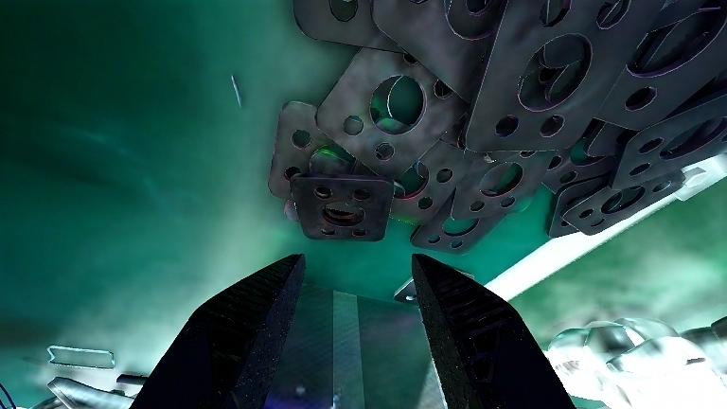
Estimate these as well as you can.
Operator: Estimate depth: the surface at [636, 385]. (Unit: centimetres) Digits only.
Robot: 24.3
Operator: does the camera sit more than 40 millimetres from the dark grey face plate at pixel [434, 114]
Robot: yes
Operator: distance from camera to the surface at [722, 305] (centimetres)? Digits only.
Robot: 31.5
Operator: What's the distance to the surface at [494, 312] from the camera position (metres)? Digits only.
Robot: 0.087
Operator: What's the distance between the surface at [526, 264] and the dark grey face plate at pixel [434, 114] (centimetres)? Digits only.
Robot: 17.2
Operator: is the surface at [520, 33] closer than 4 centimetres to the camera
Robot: no
